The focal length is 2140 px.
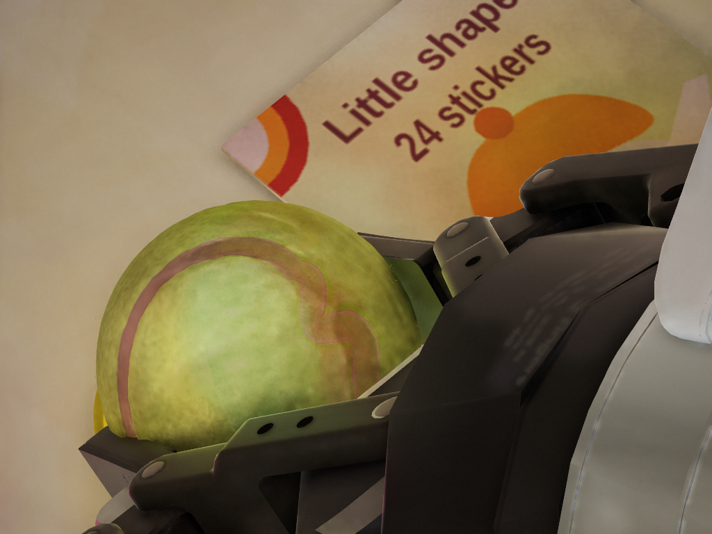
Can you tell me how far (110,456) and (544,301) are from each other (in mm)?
137

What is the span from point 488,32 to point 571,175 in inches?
6.30

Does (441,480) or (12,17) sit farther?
(12,17)

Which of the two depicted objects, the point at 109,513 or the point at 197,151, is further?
the point at 197,151

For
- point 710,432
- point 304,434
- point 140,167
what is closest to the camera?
point 710,432

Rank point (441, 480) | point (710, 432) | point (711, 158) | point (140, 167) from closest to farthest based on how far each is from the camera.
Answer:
point (710, 432)
point (711, 158)
point (441, 480)
point (140, 167)

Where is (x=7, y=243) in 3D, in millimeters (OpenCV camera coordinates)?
(-85, -6, 518)

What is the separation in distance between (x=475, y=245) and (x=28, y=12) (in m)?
0.220

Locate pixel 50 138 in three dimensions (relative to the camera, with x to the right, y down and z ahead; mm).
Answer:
(-77, -32, 535)

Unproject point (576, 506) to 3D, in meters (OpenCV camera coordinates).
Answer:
(0.026, 0.028, 0.249)

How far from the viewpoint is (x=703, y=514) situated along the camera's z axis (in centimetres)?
22.8

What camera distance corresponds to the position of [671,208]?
0.355 m

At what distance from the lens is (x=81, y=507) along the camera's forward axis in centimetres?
48.0

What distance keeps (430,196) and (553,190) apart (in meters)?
0.128

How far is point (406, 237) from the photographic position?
0.513 meters

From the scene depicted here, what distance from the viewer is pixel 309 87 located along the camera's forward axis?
0.538 m

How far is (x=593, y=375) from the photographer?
266 mm

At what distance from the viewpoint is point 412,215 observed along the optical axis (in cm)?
51.6

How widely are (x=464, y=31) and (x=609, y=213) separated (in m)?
0.152

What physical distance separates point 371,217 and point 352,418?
0.181 metres

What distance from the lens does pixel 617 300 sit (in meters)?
0.275

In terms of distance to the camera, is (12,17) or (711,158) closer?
(711,158)

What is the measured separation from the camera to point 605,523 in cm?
24.3
